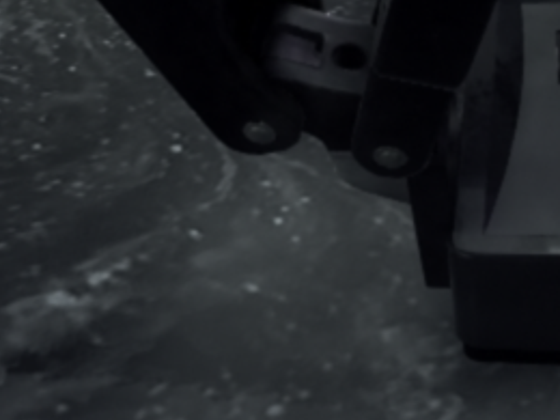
Q: Say whether the point at x=502, y=147 sits closer to the lens than the point at x=147, y=48 does.
A: no
Q: am i right that the point at x=498, y=192 is further from camera than the point at x=20, y=276
A: no
Q: farther from camera: the point at x=434, y=386 or the point at x=369, y=104?
A: the point at x=434, y=386
Q: Checking: how far is the point at x=455, y=35 from my camera right now? I need it in centimetres.
A: 11.0 centimetres
